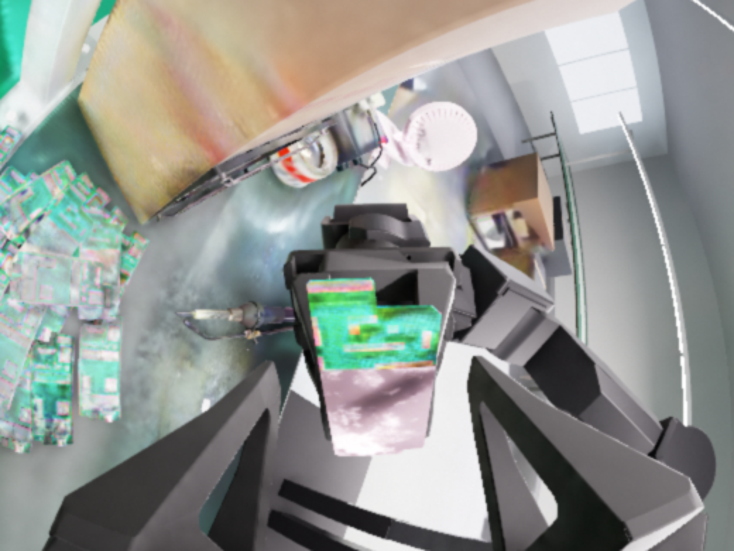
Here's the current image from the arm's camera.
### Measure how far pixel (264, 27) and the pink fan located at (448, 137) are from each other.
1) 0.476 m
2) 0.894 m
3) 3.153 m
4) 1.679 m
1)

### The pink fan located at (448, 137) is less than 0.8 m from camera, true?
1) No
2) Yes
2)

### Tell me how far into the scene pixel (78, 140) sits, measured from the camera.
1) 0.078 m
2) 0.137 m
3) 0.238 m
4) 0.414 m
3)

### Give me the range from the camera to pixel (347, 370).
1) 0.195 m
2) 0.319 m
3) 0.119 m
3)

